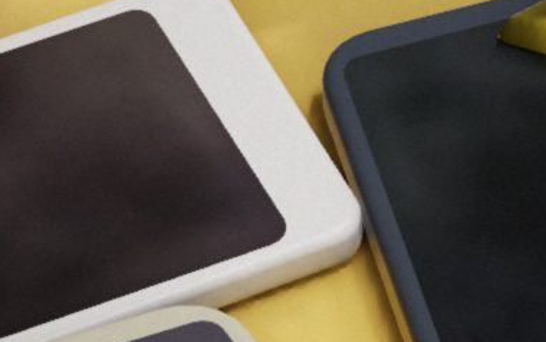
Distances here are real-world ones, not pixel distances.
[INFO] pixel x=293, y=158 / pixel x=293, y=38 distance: 4.0 cm
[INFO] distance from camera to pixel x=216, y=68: 55.6 cm
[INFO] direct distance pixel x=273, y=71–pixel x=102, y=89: 3.0 cm
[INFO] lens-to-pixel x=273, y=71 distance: 55.6 cm
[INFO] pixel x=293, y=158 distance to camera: 53.9 cm
